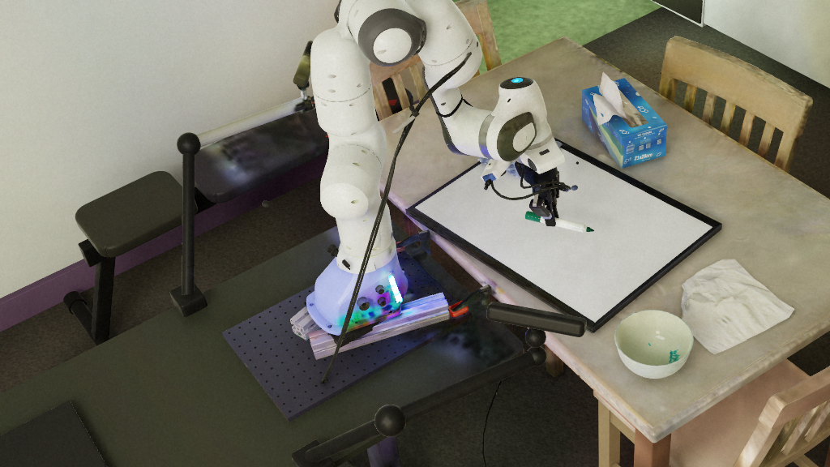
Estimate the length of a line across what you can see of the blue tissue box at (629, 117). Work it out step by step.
True size ≈ 15.0 cm
Edges: (599, 142), (647, 103)
Size in the image = sqrt((647 - 599)^2 + (142 - 103)^2) = 62 px
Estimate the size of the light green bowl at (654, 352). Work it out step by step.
True size ≈ 15.2 cm
Edges: (617, 325), (686, 359)
Size in the image = sqrt((686 - 617)^2 + (359 - 325)^2) = 77 px
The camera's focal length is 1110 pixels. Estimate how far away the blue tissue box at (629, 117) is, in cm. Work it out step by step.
Distance = focal length * true size / size in the image = 1110 * 15.0 / 62 = 268.5 cm
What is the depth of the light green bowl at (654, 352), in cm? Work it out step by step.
Distance = focal length * true size / size in the image = 1110 * 15.2 / 77 = 219.1 cm
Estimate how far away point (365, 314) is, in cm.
233.5
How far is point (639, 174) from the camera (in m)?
2.660
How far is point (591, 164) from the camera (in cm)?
268.5
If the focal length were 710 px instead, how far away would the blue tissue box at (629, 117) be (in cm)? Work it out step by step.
Distance = focal length * true size / size in the image = 710 * 15.0 / 62 = 171.8 cm
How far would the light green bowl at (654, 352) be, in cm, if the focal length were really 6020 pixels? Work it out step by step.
Distance = focal length * true size / size in the image = 6020 * 15.2 / 77 = 1188.4 cm
